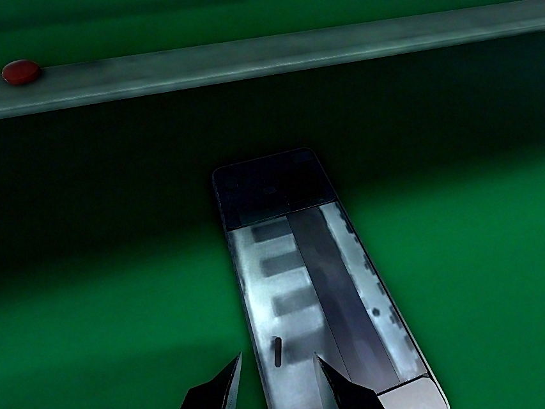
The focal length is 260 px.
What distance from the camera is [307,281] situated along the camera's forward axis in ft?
0.453

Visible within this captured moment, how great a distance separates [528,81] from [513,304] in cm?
22.1

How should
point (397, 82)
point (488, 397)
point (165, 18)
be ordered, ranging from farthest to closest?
point (165, 18)
point (397, 82)
point (488, 397)

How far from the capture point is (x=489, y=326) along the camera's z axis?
5.19 inches

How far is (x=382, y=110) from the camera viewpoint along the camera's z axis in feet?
0.704

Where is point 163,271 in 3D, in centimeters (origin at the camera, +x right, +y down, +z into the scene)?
(-6.2, 3.8, 14.3)

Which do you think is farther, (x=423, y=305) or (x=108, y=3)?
(x=108, y=3)

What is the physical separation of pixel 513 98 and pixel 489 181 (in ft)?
0.348

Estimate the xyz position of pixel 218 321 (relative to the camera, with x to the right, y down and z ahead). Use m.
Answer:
(-0.028, 0.060, 0.131)

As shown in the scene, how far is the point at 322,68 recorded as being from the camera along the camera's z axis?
244mm

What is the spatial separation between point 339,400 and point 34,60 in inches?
13.77

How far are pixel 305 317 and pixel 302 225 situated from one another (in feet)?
0.168

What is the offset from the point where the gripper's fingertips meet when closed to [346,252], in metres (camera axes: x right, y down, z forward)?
(0.040, -0.037, 0.039)

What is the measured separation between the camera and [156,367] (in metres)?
0.120

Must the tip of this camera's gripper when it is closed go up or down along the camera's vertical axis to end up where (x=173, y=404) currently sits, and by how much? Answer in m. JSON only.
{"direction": "down", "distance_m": 0.025}

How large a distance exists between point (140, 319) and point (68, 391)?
3.9 centimetres

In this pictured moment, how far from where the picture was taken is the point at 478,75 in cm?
24.1

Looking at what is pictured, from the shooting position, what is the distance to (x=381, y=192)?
17.3 cm

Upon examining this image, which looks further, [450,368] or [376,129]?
[376,129]

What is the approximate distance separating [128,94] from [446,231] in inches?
10.31

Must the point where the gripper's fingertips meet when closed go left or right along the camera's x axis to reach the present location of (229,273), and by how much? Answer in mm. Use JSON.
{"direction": "left", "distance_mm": 26}

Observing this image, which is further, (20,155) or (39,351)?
(20,155)

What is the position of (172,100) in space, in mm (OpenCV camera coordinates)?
(-86, -90, 218)

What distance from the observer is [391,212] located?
165 millimetres

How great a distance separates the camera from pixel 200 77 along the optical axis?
8.74 inches

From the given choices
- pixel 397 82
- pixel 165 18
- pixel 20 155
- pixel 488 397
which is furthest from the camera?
pixel 165 18

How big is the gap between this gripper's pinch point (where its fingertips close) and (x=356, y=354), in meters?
0.040
